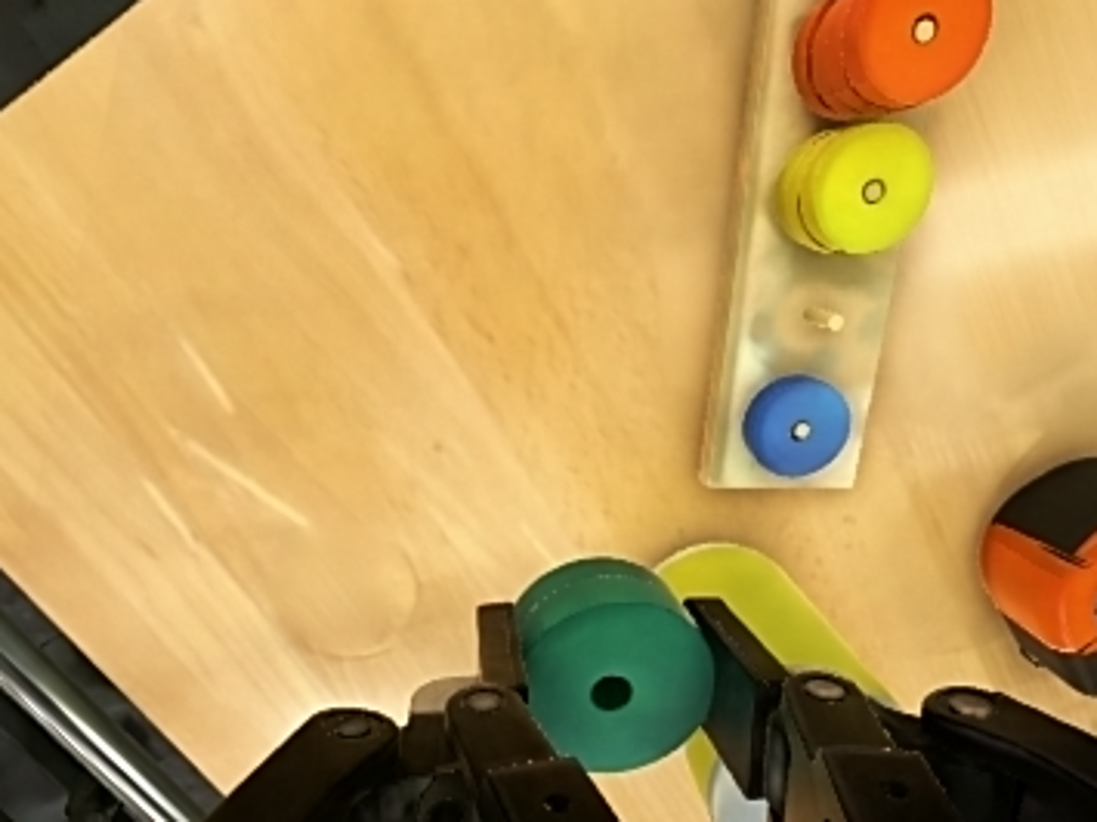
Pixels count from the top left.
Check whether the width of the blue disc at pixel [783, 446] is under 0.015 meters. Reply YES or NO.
NO

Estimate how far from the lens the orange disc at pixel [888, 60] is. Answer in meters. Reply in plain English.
Relative to the camera, the orange disc at pixel [888, 60] sits at a depth of 0.217 meters.

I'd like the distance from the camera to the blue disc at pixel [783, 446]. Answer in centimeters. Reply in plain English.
The depth of the blue disc at pixel [783, 446] is 29.1 centimeters.

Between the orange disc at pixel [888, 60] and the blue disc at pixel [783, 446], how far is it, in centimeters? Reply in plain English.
The orange disc at pixel [888, 60] lies at a distance from the blue disc at pixel [783, 446] of about 12.5 centimeters.

